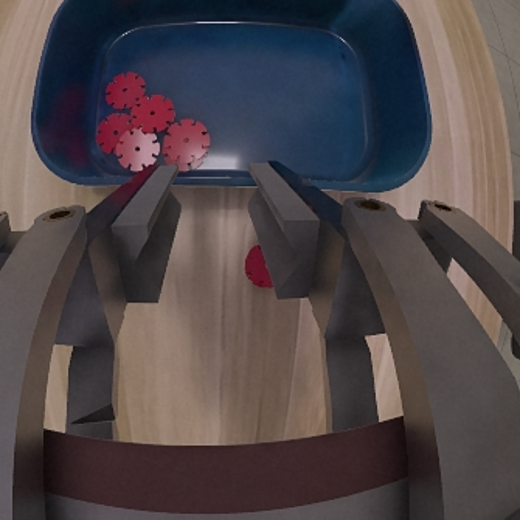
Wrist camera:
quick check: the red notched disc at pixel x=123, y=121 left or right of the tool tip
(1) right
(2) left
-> (2)
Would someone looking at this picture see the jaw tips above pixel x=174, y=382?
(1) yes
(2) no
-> (1)
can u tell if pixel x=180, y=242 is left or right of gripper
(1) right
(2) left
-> (2)
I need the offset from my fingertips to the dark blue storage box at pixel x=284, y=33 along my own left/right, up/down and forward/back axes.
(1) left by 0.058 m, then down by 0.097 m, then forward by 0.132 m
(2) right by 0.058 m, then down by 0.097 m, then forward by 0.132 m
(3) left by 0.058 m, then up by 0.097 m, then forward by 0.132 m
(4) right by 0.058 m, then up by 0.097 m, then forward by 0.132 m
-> (4)
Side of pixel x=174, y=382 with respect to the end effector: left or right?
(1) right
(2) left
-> (2)
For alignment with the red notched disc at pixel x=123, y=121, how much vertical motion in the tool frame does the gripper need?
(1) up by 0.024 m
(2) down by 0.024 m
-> (1)
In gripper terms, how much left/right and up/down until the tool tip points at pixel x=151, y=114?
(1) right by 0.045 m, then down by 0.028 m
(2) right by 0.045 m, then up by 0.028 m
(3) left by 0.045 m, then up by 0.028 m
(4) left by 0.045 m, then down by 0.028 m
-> (3)
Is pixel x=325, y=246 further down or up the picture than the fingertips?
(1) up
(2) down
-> (2)
